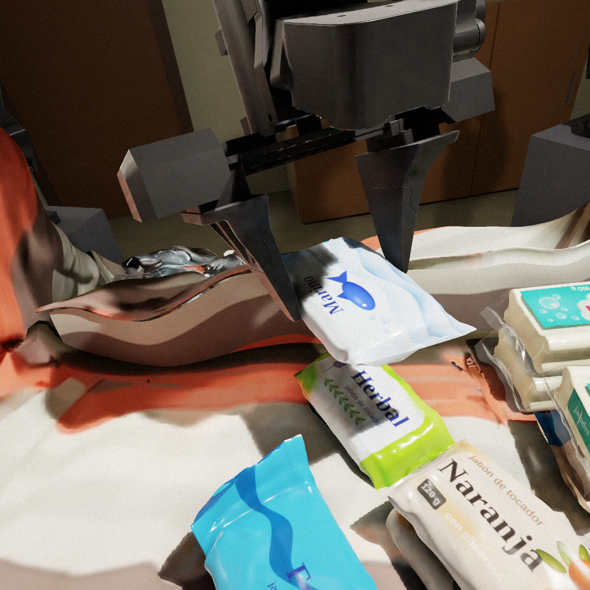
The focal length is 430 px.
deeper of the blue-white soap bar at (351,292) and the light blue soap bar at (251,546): blue-white soap bar
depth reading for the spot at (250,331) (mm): 349
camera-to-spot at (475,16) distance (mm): 149
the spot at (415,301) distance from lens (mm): 218
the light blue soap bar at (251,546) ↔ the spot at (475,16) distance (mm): 226
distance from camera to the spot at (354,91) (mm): 140
